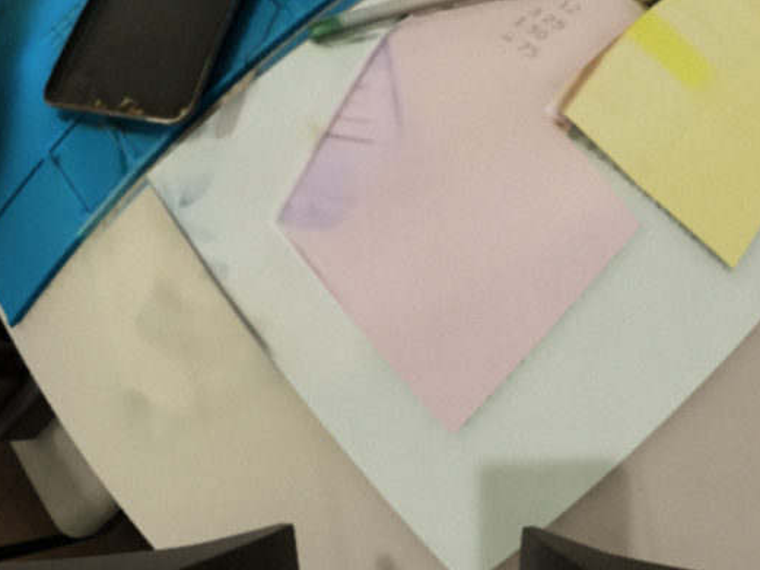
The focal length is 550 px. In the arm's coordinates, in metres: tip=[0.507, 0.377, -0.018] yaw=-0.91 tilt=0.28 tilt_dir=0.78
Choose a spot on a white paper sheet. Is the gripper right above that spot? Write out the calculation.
White paper sheet: pixel (531, 470)
Where the gripper would land: (423, 501)
Offset right in the image: about 0.034 m
Offset up in the image: about 0.009 m
Image right, in the arm's axes = (cos(yaw), sin(yaw)) = (cos(-0.91), sin(-0.91)) = (0.614, -0.790)
Image up, in the arm's axes = (-sin(yaw), cos(yaw)) = (0.790, 0.614)
Move = offset right * image right + offset up * image up = 0.034 * (0.614, -0.790) + 0.009 * (0.790, 0.614) = (0.028, -0.021) m
New position = tip + move = (0.507, 0.377) + (0.028, -0.021) = (0.535, 0.356) m
Distance to move = sqrt(0.028^2 + (-0.021)^2) = 0.035 m
Lined up (within 0.02 m)? 0.035 >= 0.02, so no
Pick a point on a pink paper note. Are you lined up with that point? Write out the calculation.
Pink paper note: pixel (435, 274)
Where the gripper would land: (423, 501)
Offset right in the image: about 0.004 m
Offset up in the image: about 0.070 m
Image right, in the arm's axes = (cos(yaw), sin(yaw)) = (cos(-0.91), sin(-0.91)) = (0.614, -0.790)
Image up, in the arm's axes = (-sin(yaw), cos(yaw)) = (0.790, 0.614)
Move = offset right * image right + offset up * image up = 0.004 * (0.614, -0.790) + 0.070 * (0.790, 0.614) = (0.058, 0.040) m
New position = tip + move = (0.507, 0.377) + (0.058, 0.040) = (0.565, 0.417) m
Distance to move = sqrt(0.058^2 + 0.040^2) = 0.070 m
Lined up (within 0.02 m)? 0.070 >= 0.02, so no
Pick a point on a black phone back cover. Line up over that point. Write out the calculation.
Black phone back cover: pixel (153, 12)
Where the gripper would land: (423, 501)
Offset right in the image: about -0.114 m
Offset up in the image: about 0.186 m
Image right, in the arm's axes = (cos(yaw), sin(yaw)) = (cos(-0.91), sin(-0.91)) = (0.614, -0.790)
Image up, in the arm's axes = (-sin(yaw), cos(yaw)) = (0.790, 0.614)
Move = offset right * image right + offset up * image up = -0.114 * (0.614, -0.790) + 0.186 * (0.790, 0.614) = (0.077, 0.204) m
New position = tip + move = (0.507, 0.377) + (0.077, 0.204) = (0.584, 0.581) m
Distance to move = sqrt(0.077^2 + 0.204^2) = 0.218 m
Lined up before the move (within 0.02 m)? 0.218 >= 0.02, so no
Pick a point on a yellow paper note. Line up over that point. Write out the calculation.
Yellow paper note: pixel (683, 76)
Where the gripper would land: (423, 501)
Offset right in the image: about 0.097 m
Offset up in the image: about 0.145 m
Image right, in the arm's axes = (cos(yaw), sin(yaw)) = (cos(-0.91), sin(-0.91)) = (0.614, -0.790)
Image up, in the arm's axes = (-sin(yaw), cos(yaw)) = (0.790, 0.614)
Move = offset right * image right + offset up * image up = 0.097 * (0.614, -0.790) + 0.145 * (0.790, 0.614) = (0.174, 0.012) m
New position = tip + move = (0.507, 0.377) + (0.174, 0.012) = (0.681, 0.389) m
Distance to move = sqrt(0.174^2 + 0.012^2) = 0.174 m
Lined up before the move (within 0.02 m)? 0.174 >= 0.02, so no
